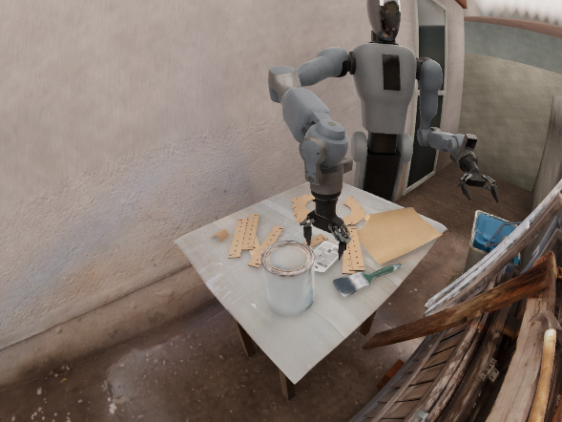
Input: Between the holed strip @ x=240, y=226 and the large tan paper sheet @ x=383, y=227, what's the distance?
(A) 5 in (B) 36 in (C) 9 in (D) 18 in
Output: (D) 18 in
Input: Assess if the large tan paper sheet @ x=383, y=227 is at a larger distance from the camera than the long white moulding board @ x=471, y=271.
(A) No (B) Yes
Output: (A) No
Input: The green handled paint brush @ x=347, y=286 vs the holed strip @ x=240, y=226, which is nearer the lens?
(A) the green handled paint brush (B) the holed strip
Output: (A) the green handled paint brush
Input: Next: the point at x=288, y=155 or the point at x=363, y=327, which is closer to the camera?
(A) the point at x=288, y=155 (B) the point at x=363, y=327
Output: (B) the point at x=363, y=327
Input: distance camera the point at x=71, y=283
(A) 67 in (B) 34 in
Output: (B) 34 in
